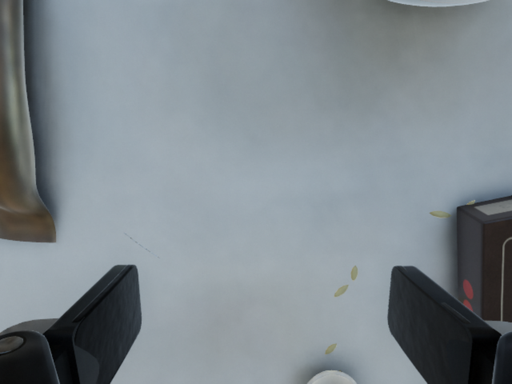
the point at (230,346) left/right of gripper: left
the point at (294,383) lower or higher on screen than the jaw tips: lower
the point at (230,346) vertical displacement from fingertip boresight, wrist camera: down 2.4 inches
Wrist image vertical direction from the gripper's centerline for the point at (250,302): down
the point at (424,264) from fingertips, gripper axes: right 3.1 inches; down 0.6 inches; forward 1.7 inches
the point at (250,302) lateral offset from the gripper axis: left 0.2 inches
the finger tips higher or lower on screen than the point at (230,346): higher
